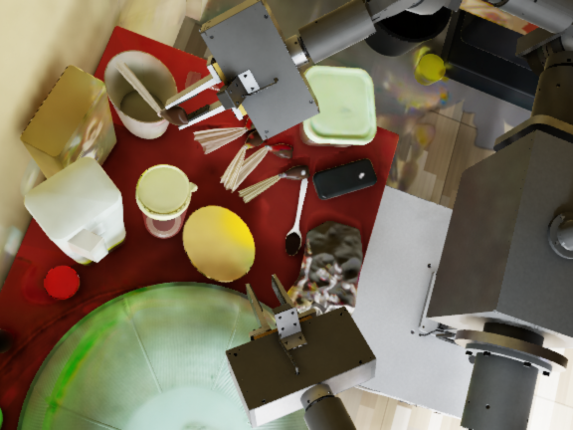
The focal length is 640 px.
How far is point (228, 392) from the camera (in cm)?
96.9
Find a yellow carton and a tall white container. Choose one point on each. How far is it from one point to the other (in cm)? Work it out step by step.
Yellow carton: at (70, 121), depth ≈ 89.5 cm
Tall white container: at (81, 191), depth ≈ 81.4 cm
Gap in the image plane ≈ 10.9 cm
Depth gap = 89.5 - 81.4 = 8.1 cm
Straight-line distance = sqrt(gap in the image plane^2 + depth gap^2) = sqrt(10.9^2 + 8.1^2) = 13.6 cm
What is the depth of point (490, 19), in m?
1.603
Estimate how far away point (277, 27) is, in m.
0.768
